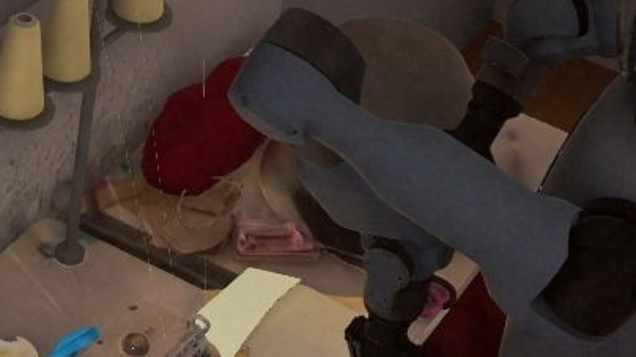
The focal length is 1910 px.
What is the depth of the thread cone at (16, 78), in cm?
223.7
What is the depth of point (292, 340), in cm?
244.6
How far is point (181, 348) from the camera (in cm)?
215.4
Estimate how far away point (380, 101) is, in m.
2.532
